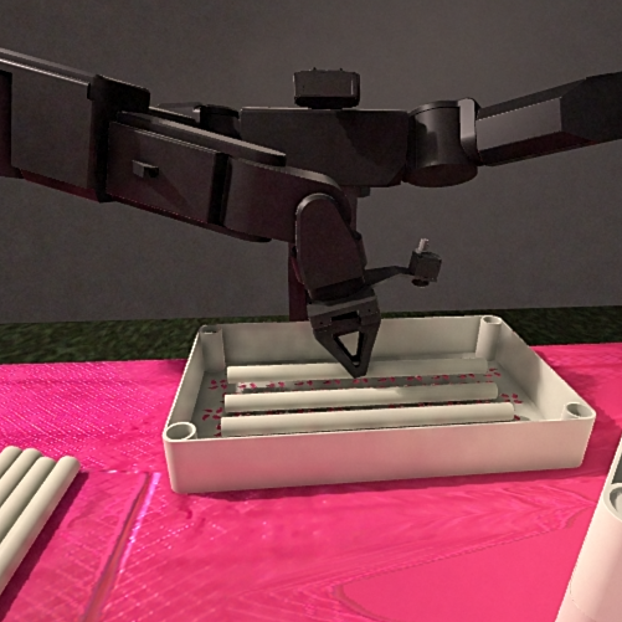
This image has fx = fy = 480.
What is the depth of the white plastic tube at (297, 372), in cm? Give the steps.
True span ≈ 12.5 cm
Edges: (227, 375), (346, 370)
Apparent span = √((346 − 227)² + (375 − 370)²) = 119 px
Distance = focal length × true span ÷ apparent span = 480 × 12.5 ÷ 119 = 50.4 cm
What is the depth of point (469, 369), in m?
0.524
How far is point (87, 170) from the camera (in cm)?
40.8
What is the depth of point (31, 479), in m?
0.373
